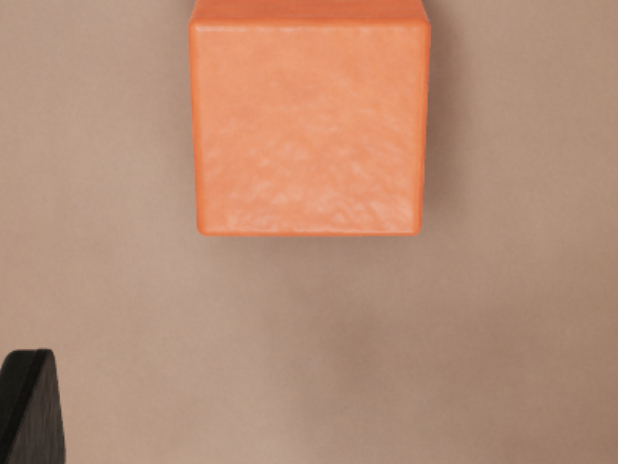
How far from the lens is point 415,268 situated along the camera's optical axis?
0.329m

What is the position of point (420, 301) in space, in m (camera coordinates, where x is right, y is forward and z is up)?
(0.031, 0.333, -0.019)

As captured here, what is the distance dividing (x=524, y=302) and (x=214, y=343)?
0.088 metres

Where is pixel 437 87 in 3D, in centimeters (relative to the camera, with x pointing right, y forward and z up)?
(3.3, 30.7, 3.7)

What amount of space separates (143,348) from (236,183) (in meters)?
0.094

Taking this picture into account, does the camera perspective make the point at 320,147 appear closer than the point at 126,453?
Yes

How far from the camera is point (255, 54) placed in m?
0.250

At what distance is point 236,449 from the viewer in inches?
13.94

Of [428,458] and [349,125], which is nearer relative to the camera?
[349,125]

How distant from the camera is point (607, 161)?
0.316m

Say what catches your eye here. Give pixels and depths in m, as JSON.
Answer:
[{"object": "orange block", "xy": [280, 153], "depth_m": 0.259}]

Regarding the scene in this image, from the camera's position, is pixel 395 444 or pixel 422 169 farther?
pixel 395 444

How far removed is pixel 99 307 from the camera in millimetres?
334

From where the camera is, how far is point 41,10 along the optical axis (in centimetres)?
29.8

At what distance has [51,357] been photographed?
0.549 feet

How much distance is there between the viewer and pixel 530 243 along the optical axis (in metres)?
0.326

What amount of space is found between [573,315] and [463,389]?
3.8 centimetres

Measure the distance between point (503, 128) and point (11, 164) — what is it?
0.130m
